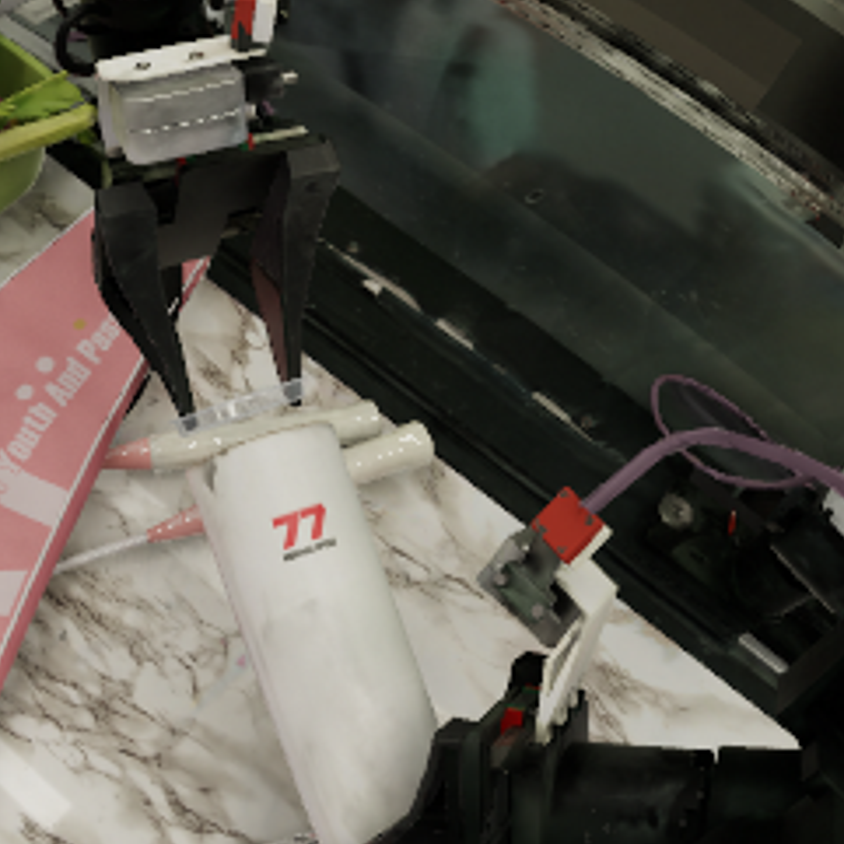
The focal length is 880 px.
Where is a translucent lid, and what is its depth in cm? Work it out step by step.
Position in the image: (208, 414)
Opposite edges: (178, 428), (304, 387)
Size in pixels = √((304 − 178)² + (428 − 387)²) = 133 px
Real size ≈ 5.8 cm
Depth = focal length × real size / size in pixels = 880 × 5.8 / 133 = 38.4 cm
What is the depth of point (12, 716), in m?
0.49
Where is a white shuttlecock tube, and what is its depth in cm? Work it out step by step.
Position in the image: (330, 628)
Opposite edges: (252, 664), (398, 613)
Size in pixels = √((398 − 252)² + (664 − 613)²) = 155 px
Real size ≈ 6.2 cm
Depth = focal length × real size / size in pixels = 880 × 6.2 / 155 = 35.2 cm
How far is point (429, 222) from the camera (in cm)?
75.8
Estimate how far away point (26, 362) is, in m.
0.54
